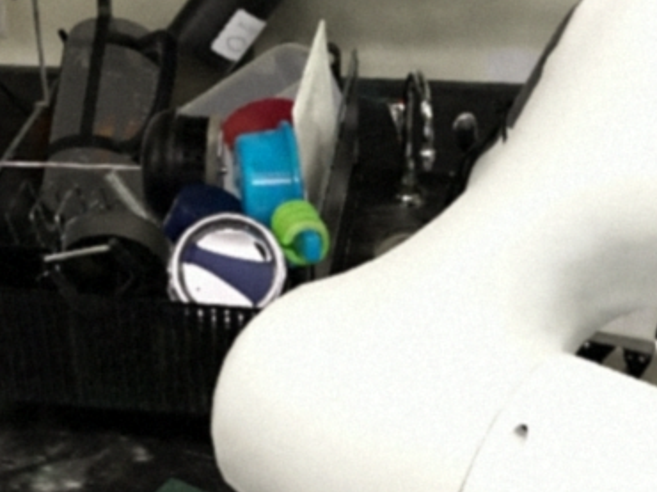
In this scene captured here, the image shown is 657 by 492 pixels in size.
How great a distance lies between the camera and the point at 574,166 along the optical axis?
1.502ft

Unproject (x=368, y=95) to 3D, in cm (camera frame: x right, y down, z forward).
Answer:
(4.3, -16.1, 140.4)

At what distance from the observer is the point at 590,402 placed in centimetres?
44.0

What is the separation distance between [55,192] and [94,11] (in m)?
0.298

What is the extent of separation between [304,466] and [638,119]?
17.0cm

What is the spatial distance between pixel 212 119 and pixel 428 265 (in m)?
0.626

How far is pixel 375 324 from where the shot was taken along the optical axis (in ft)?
1.535

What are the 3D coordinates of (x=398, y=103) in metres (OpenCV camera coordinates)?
(0.074, -0.149, 1.377)

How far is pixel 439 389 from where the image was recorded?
1.477 feet

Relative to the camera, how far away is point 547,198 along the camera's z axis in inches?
18.00

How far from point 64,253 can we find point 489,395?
571 mm

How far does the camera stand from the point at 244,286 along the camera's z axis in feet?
3.184

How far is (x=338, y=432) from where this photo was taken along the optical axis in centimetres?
45.9

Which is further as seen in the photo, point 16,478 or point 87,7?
point 87,7

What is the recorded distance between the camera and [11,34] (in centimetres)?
142.1

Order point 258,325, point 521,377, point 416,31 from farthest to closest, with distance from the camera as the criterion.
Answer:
point 416,31, point 258,325, point 521,377

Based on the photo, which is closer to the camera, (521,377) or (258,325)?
(521,377)
